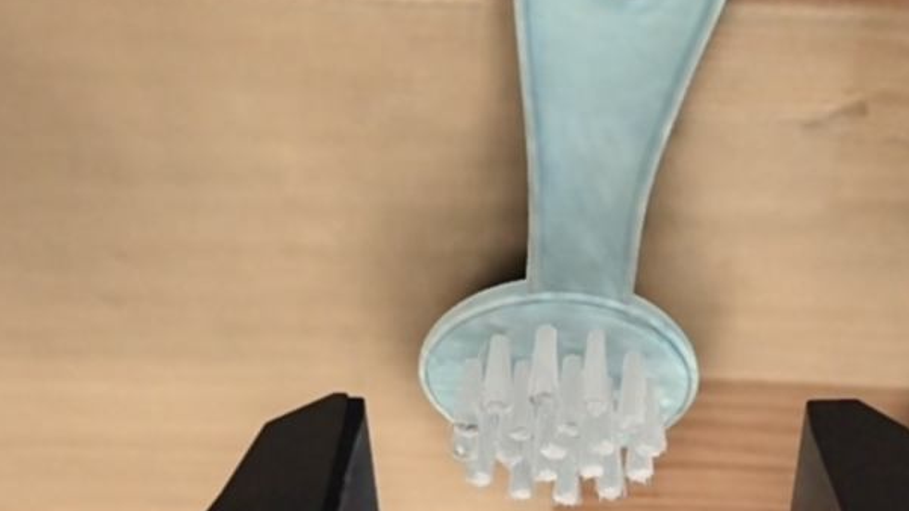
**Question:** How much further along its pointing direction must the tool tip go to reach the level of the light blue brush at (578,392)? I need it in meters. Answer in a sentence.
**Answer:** Along the gripper's pointing direction, the light blue brush at (578,392) lies ahead of the fingertips by 0.019 meters.

